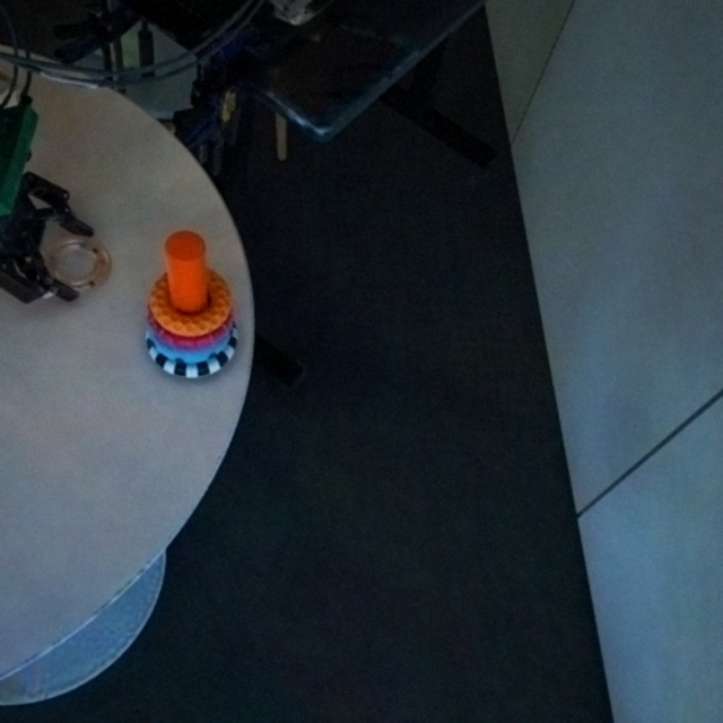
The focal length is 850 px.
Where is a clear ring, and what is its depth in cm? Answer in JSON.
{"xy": [88, 245], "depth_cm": 104.0}
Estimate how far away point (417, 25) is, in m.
1.324
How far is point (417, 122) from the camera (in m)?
2.530
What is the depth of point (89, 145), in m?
1.139
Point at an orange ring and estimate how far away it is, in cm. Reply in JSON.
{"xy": [159, 303], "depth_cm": 92.4}
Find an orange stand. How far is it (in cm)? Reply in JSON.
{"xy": [188, 259], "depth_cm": 84.6}
